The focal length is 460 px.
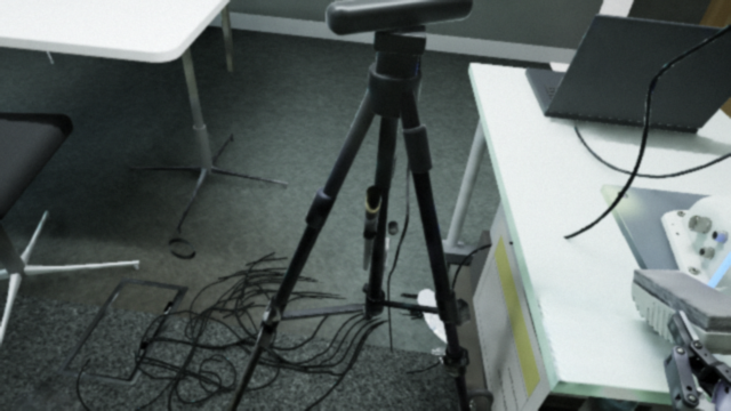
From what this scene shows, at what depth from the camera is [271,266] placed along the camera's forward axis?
156.5 cm

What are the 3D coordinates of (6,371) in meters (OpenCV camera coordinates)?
(-0.956, 0.442, 1.216)

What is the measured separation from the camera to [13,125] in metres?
1.260

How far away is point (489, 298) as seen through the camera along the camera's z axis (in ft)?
2.533

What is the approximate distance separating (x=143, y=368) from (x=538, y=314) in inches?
43.48

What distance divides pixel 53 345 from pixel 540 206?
134.1 cm

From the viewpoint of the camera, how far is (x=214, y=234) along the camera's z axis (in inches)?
65.59

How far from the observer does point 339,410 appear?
3.922 ft

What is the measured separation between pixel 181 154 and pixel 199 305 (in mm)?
876

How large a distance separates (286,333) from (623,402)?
1009 mm

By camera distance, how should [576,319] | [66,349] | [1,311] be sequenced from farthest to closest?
[1,311]
[66,349]
[576,319]

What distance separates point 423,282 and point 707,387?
1.143 meters

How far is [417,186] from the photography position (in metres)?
0.568

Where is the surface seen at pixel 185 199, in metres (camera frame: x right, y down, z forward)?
(-0.712, -0.025, 1.808)

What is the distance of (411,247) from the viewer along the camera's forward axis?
1685 millimetres

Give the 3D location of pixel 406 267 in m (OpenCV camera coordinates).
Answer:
(0.142, 0.218, 1.604)

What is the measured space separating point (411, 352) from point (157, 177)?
127.3 centimetres

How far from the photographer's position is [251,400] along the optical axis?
3.940 ft

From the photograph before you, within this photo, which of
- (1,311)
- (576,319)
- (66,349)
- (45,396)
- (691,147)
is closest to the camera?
(576,319)

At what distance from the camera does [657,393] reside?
19.93 inches

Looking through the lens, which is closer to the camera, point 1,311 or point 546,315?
point 546,315

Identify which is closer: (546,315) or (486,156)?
(546,315)

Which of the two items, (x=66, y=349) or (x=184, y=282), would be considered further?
(x=184, y=282)
